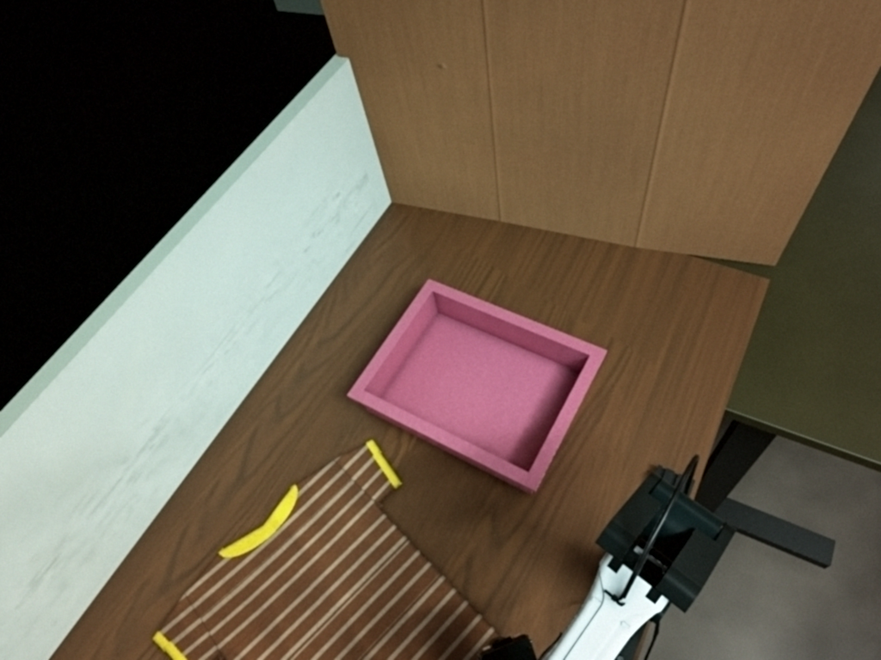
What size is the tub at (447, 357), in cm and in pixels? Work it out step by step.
True size ~ 36.4 cm
Opposite edges: (391, 332), (570, 423)
Size in pixels = sqrt((570 - 391)**2 + (423 - 332)**2) = 201 px
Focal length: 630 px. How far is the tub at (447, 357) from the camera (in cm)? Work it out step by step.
Depth = focal length * true size / size in pixels = 630 * 36.4 / 201 = 114.1 cm
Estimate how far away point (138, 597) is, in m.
1.053
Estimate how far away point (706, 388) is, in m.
1.124
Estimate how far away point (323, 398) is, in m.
1.212
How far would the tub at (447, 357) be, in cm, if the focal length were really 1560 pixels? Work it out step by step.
Depth = focal length * true size / size in pixels = 1560 * 36.4 / 201 = 282.5 cm
